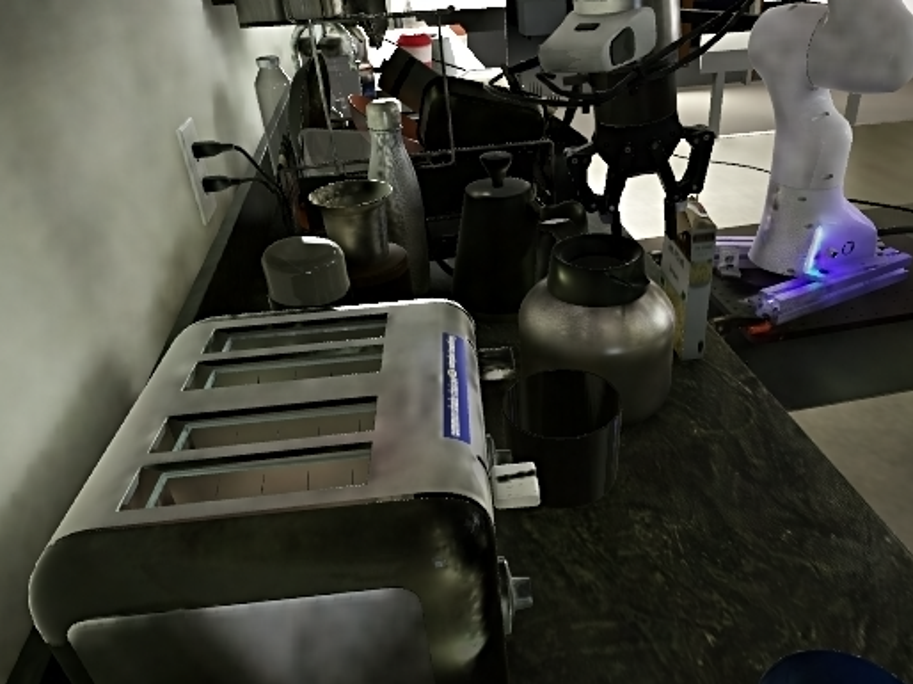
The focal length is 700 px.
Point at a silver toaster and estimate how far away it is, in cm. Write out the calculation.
Location: (345, 491)
Edge pixels: (71, 504), (538, 504)
Span in pixels = 538 − 71 = 467 px
Actual span ≈ 25.9 cm
Depth = focal length × actual span ÷ span in pixels = 700 × 25.9 ÷ 467 = 38.8 cm
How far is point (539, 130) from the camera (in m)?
1.03
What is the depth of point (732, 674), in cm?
48.2
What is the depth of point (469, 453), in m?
0.41
